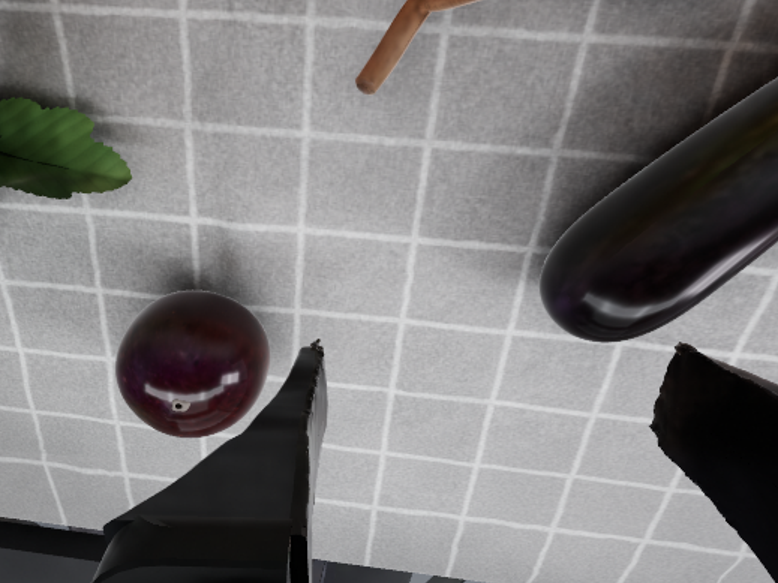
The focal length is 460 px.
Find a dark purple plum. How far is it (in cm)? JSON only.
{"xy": [207, 343], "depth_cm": 17.2}
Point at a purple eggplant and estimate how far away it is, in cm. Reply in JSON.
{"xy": [733, 212], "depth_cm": 13.8}
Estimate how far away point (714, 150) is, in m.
0.143
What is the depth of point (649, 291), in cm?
14.8
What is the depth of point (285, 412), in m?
0.085
